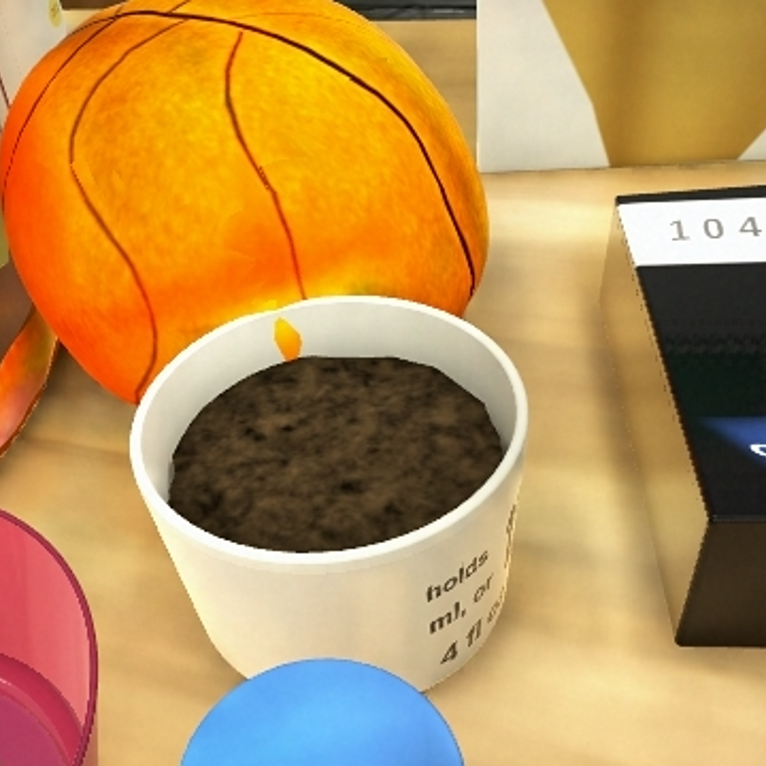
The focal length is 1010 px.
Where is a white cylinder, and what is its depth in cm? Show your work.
Pixel: (411, 584)
Endpoints: (134, 473), (519, 502)
Span in pixels = sqrt((519 - 134)^2 + (502 - 473)^2) = 386 px
True span: about 7.6 cm
Depth = focal length * true span / span in pixels = 1010 * 7.6 / 386 = 19.9 cm
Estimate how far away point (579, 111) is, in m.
0.362
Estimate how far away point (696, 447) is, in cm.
20.7
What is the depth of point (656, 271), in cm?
25.8
